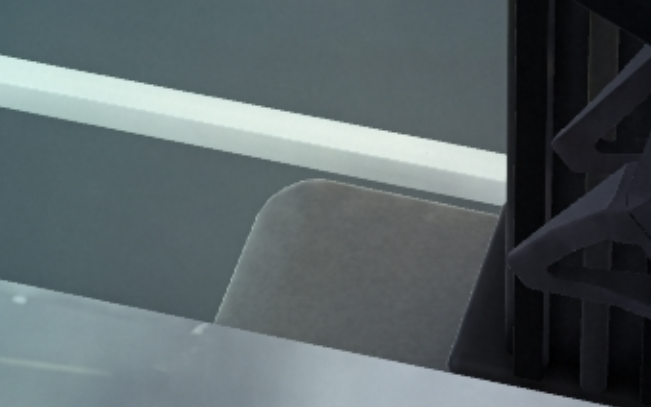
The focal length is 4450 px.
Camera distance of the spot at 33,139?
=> Approx. 2.81 metres.
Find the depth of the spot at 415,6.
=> Approx. 2.87 metres.
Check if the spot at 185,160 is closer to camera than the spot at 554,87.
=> Nope.
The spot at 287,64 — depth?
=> Approx. 2.84 metres.
